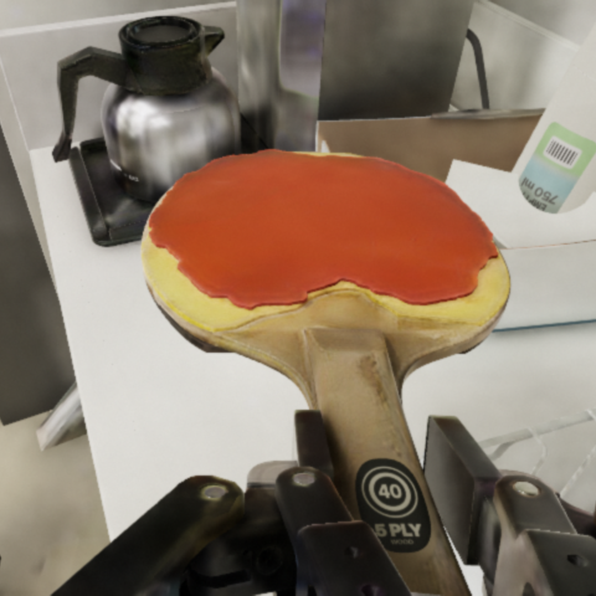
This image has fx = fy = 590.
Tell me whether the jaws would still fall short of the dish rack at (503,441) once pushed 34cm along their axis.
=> Nope.
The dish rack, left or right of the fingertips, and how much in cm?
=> With respect to the gripper tips, the lateral displacement of the dish rack is 11.9cm right.
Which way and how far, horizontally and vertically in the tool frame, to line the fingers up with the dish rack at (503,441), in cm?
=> In the gripper's own frame, pointing the fingers straight at the dish rack at (503,441) calls for a shift of 11.9cm right and 8.7cm down.
